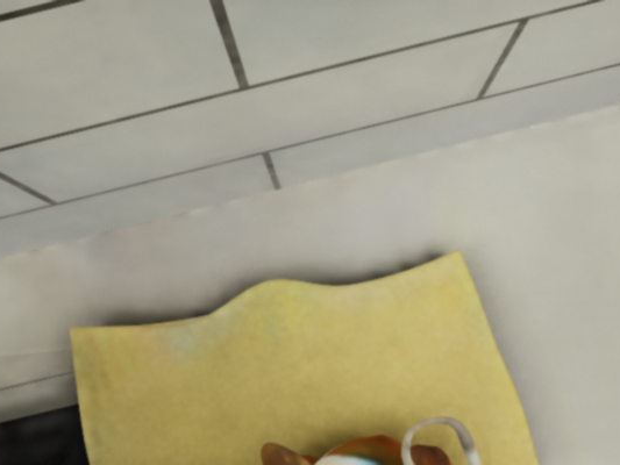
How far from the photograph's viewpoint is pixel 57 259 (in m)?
0.184

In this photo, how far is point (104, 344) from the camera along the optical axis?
168mm

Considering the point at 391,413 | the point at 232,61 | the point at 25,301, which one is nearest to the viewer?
the point at 232,61

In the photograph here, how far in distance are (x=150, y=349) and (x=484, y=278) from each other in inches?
3.51

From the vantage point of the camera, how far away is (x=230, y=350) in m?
0.166

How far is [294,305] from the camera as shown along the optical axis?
0.168m

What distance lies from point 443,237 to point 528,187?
0.027 meters

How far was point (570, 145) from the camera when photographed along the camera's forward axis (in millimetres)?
184

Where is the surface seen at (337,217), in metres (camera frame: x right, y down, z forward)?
(0.008, -0.004, 0.183)

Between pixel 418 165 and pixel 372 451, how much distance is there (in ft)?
0.271

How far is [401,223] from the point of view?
18.2 cm

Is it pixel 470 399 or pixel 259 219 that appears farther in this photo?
pixel 259 219

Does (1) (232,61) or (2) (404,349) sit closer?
(1) (232,61)

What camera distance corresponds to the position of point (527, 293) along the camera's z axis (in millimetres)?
178

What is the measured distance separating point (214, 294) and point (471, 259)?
70 mm

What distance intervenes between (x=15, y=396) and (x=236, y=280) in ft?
0.213

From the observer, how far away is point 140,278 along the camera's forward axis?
18.2 cm

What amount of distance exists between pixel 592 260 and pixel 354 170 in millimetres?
68

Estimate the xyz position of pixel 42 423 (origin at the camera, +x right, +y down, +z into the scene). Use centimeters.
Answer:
(-6.9, 5.0, 17.2)

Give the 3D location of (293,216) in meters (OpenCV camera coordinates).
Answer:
(-0.004, -0.004, 0.184)

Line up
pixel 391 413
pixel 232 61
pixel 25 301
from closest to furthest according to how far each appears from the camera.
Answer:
1. pixel 232 61
2. pixel 391 413
3. pixel 25 301

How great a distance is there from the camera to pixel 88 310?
0.181 metres

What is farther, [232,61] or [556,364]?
[556,364]
